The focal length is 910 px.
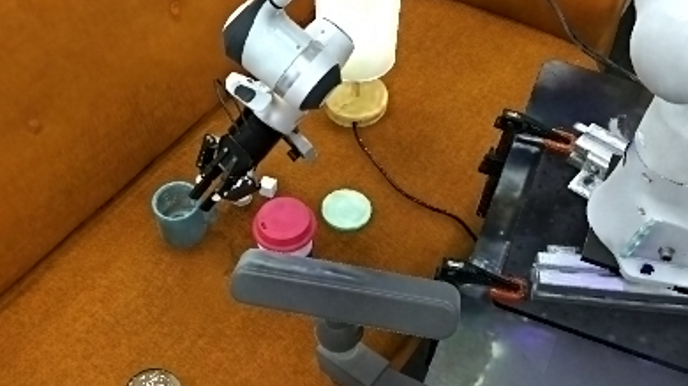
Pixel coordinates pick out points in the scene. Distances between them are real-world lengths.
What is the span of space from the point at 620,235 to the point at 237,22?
1.915ft

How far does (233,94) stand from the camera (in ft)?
4.561

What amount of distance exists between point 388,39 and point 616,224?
0.592 meters

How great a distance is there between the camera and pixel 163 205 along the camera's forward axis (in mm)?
1533

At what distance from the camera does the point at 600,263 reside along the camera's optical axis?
3.680 feet

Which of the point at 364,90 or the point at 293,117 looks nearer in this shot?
the point at 293,117

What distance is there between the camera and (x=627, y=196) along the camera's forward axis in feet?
3.560

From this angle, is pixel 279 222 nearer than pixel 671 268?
No

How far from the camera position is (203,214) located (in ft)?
5.013

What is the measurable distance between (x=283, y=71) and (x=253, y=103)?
0.384ft

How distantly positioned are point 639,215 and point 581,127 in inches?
11.27

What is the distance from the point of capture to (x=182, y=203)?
155.7 centimetres

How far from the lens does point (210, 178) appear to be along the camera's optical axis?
1.475 metres

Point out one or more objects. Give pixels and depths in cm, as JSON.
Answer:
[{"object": "teal mug", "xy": [175, 212], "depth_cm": 156.9}, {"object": "light green disc", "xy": [334, 212], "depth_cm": 157.7}, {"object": "pink lid", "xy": [291, 221], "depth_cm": 135.5}]

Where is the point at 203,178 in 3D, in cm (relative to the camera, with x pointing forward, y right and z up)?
(146.7, -22.8, 2.3)

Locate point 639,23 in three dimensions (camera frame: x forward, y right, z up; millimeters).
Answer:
(872, 267, 154)

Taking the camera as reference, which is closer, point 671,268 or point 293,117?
point 671,268

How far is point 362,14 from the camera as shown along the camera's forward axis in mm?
1489
